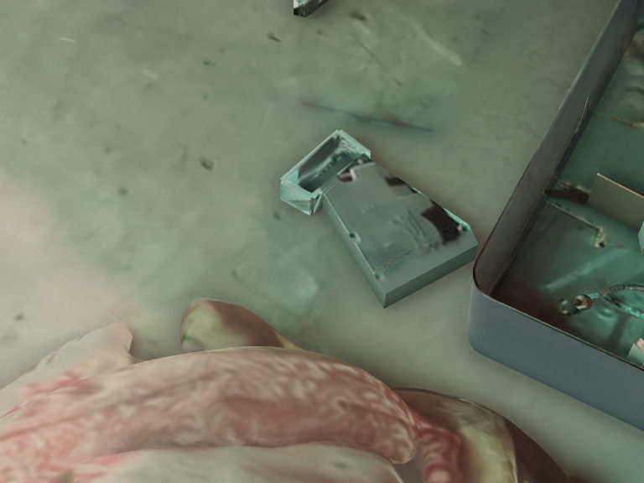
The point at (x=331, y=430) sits 56.9 centimetres from the camera.
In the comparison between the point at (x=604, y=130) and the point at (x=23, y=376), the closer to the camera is the point at (x=23, y=376).
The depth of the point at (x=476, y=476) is 57.3 centimetres.
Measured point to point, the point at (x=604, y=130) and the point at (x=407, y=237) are 12.2 centimetres apart.
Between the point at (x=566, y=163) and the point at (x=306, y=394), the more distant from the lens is the point at (x=566, y=163).
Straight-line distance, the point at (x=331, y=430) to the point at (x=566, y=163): 20.1 centimetres.
